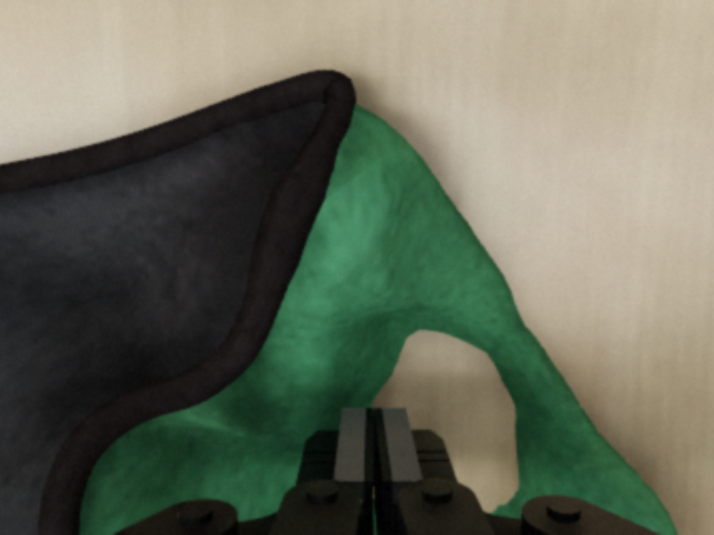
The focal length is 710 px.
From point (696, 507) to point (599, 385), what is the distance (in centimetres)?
4.1

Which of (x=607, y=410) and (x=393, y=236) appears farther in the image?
(x=607, y=410)

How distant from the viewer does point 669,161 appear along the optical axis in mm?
163

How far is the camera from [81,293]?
0.518 feet

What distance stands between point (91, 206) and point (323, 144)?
0.185 feet

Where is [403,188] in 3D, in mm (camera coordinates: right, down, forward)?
(9, -16, 140)

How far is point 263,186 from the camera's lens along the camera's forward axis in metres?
0.15

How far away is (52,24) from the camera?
0.529 feet

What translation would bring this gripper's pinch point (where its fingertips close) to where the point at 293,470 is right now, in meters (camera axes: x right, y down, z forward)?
(-0.019, 0.008, 0.023)

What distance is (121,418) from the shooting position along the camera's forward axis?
0.14m

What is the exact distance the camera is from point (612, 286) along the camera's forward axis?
0.549 ft

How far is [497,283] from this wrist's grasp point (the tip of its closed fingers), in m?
0.05

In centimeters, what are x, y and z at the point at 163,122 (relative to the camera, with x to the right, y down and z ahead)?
(-4.4, -3.3, 16.1)

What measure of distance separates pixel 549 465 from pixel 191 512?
0.10 metres

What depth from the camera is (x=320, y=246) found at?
0.443 ft

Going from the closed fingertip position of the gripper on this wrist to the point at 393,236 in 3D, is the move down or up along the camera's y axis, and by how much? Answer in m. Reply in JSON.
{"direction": "up", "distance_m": 0.047}

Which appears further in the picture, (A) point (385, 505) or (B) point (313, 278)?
(B) point (313, 278)

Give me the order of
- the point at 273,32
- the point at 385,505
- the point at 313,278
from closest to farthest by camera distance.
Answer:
the point at 385,505, the point at 313,278, the point at 273,32

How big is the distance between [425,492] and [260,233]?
0.06 metres

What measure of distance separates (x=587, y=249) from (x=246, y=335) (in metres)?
0.08

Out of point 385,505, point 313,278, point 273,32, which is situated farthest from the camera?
point 273,32

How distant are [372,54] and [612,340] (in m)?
0.09

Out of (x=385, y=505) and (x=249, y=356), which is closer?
(x=385, y=505)

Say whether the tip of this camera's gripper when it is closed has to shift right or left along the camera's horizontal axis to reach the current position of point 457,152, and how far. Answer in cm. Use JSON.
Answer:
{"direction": "right", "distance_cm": 2.0}

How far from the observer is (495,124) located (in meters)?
0.16

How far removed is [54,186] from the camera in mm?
157

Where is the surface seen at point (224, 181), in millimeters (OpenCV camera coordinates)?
(-29, -19, 155)
